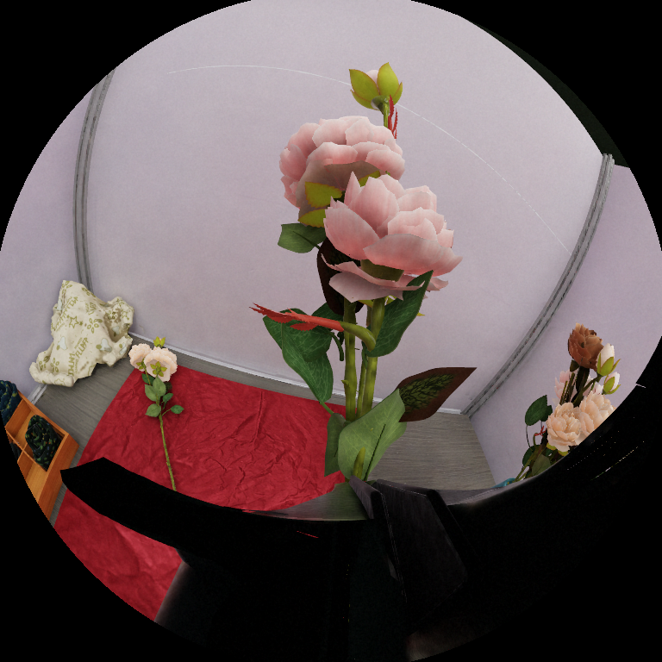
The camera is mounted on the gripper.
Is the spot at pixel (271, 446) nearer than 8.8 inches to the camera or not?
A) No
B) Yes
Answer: A
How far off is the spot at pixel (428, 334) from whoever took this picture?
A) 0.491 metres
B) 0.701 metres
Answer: A
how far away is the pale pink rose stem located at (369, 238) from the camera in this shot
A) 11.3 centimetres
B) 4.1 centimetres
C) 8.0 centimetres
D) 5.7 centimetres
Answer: D
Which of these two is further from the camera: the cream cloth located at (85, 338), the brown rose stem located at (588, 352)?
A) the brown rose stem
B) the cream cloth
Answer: B
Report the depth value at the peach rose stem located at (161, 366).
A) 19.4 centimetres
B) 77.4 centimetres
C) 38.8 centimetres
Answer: C
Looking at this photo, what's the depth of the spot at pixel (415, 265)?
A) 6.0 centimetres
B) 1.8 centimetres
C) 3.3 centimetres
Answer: A
